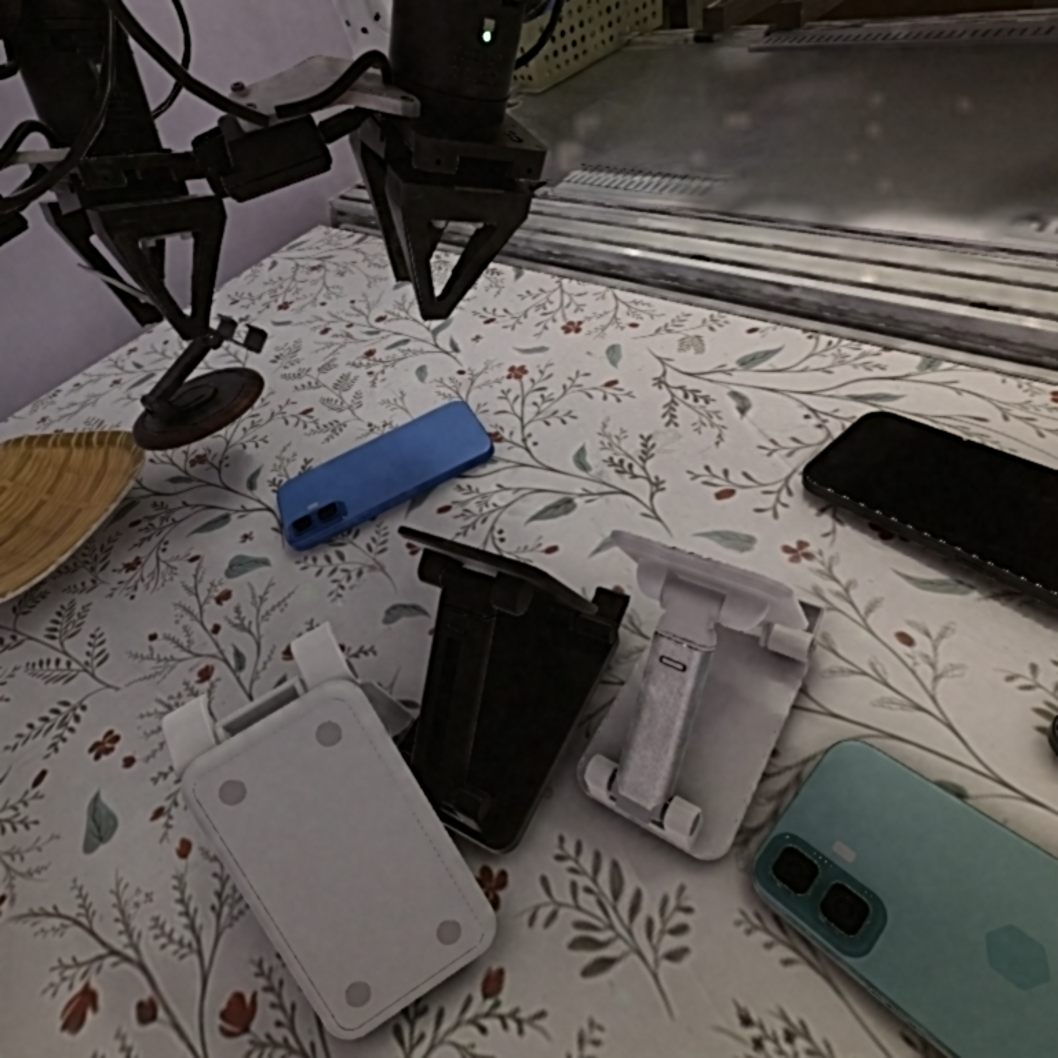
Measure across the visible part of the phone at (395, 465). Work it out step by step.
Physical size: about 14.7 cm
Edge pixels: (282, 523), (480, 423)
Apparent size = sqrt((480 - 282)^2 + (523 - 423)^2) = 222 px
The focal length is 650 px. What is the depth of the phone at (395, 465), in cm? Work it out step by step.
Depth = focal length * physical size / apparent size = 650 * 14.7 / 222 = 43.0 cm
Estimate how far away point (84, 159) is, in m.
0.334
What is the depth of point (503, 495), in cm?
40.6
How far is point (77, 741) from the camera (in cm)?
36.1
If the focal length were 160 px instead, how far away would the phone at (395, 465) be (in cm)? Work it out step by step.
Depth = focal length * physical size / apparent size = 160 * 14.7 / 222 = 10.6 cm
